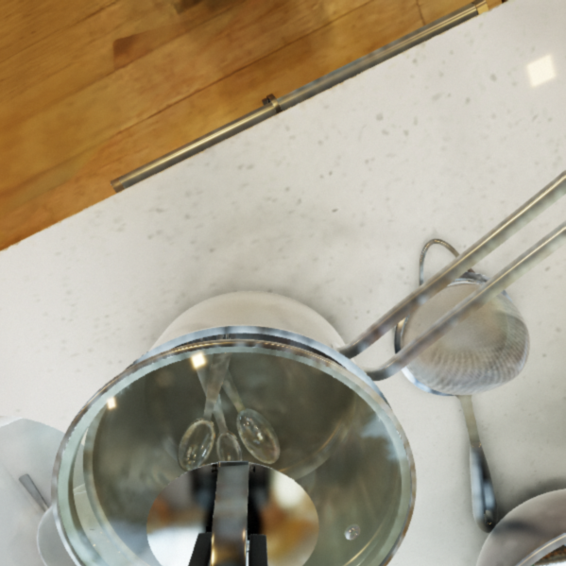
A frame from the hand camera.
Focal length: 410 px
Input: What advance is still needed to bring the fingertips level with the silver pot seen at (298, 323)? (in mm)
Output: 62 millimetres
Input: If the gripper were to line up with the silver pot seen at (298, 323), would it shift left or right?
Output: Right
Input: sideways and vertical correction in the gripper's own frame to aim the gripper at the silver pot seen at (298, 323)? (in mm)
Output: Right 32 millimetres and up 93 millimetres
